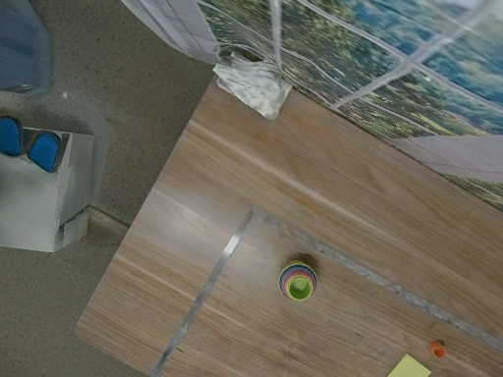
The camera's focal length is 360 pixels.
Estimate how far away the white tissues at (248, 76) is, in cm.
70.5
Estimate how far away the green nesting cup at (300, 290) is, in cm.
75.0
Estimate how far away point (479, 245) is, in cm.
81.3
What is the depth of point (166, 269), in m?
0.819
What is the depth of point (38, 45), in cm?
149.4
